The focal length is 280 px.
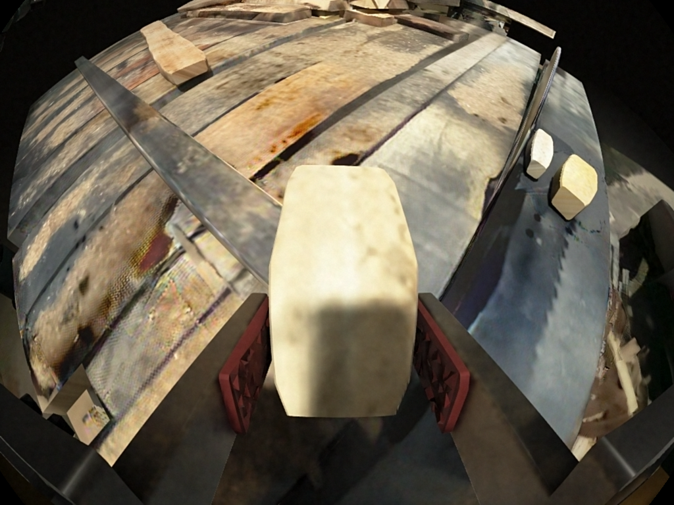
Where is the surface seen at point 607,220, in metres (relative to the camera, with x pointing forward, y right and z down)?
(0.180, 0.268, -0.032)

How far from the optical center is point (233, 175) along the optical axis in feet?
0.51

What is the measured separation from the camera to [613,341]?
0.72 metres

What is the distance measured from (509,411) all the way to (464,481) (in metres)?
0.12

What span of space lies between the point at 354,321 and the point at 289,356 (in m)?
0.02

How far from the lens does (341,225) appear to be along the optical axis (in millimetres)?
81

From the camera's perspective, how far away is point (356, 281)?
0.233 feet

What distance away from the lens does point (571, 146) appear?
0.760 feet

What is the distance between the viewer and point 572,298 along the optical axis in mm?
143

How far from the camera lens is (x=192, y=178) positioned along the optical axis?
15.6cm

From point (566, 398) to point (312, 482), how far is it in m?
0.15

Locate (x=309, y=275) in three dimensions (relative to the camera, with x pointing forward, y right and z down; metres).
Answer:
(0.072, -0.007, 0.006)

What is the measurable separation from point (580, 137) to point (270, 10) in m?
0.57

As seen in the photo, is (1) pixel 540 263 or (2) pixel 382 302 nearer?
(2) pixel 382 302

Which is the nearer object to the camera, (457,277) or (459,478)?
(459,478)

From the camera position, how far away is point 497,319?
0.14 metres
